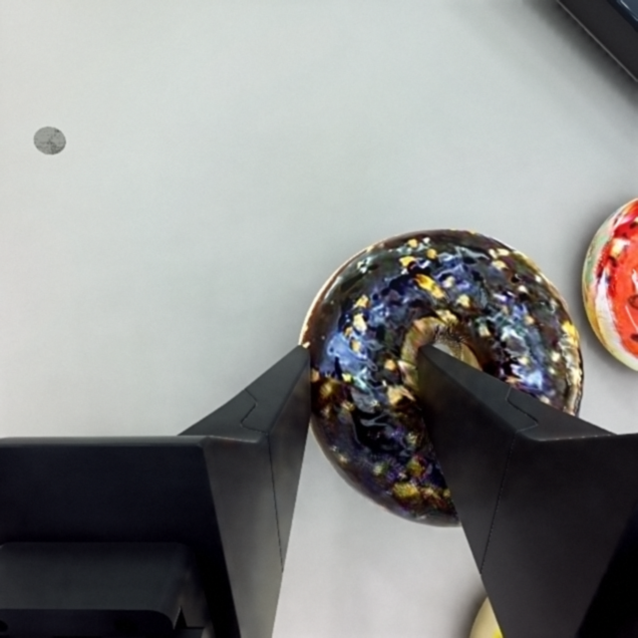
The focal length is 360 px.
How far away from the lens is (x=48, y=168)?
0.470 feet

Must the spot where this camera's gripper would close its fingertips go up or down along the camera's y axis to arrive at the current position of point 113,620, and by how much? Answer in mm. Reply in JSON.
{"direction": "down", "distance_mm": 18}

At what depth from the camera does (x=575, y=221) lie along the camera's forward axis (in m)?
0.191

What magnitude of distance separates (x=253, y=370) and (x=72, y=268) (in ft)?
0.270

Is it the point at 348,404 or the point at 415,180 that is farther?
the point at 415,180

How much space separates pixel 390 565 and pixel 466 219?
166 millimetres

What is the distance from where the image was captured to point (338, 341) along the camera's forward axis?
99 millimetres

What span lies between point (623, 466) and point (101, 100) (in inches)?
7.72

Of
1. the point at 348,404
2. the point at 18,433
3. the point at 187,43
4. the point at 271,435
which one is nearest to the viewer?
the point at 271,435

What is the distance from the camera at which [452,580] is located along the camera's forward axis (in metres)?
0.166

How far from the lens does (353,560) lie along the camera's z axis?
6.22 inches

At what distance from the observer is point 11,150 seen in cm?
14.1

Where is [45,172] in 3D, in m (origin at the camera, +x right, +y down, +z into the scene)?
(-0.109, -0.058, 0.143)

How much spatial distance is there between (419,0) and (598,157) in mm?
125

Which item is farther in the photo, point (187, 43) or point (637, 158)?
point (637, 158)

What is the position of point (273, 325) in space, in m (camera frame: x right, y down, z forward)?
(-0.020, 0.003, 0.157)

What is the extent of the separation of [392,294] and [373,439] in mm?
40

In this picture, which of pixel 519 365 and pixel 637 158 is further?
pixel 637 158

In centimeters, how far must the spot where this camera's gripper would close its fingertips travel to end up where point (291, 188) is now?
9.1

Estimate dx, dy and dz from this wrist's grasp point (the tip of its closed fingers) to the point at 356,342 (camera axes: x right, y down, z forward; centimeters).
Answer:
(-0.2, -0.6, -1.4)

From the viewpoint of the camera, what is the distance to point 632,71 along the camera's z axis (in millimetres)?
197

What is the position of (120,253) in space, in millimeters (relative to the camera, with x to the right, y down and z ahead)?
(-81, -27, 147)

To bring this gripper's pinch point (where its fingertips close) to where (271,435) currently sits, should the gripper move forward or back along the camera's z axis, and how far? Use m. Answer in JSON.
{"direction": "back", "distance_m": 0.049}

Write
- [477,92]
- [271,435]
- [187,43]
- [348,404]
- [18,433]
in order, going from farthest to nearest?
[477,92], [187,43], [18,433], [348,404], [271,435]

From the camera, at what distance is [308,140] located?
0.165 m

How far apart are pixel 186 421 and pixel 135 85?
14.2cm

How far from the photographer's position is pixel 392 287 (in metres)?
0.101
